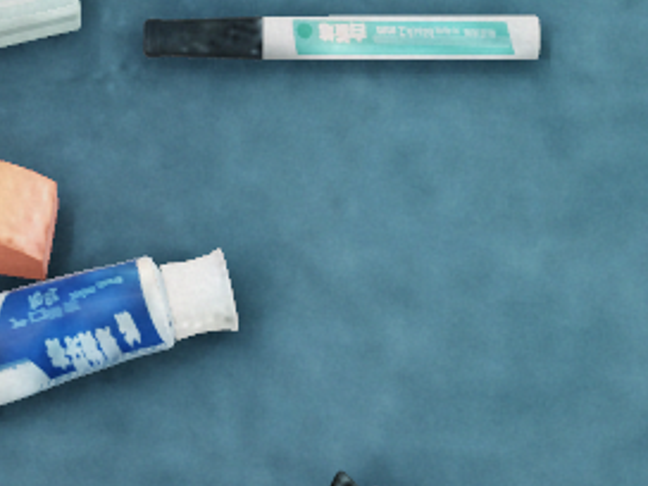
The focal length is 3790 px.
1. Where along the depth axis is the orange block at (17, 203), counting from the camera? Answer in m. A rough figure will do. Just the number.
1.3
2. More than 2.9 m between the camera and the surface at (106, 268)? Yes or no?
no
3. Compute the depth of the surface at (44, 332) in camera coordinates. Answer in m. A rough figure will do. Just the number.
1.3
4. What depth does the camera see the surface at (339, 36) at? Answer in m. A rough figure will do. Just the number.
1.4
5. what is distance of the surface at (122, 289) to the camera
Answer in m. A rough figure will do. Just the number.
1.3
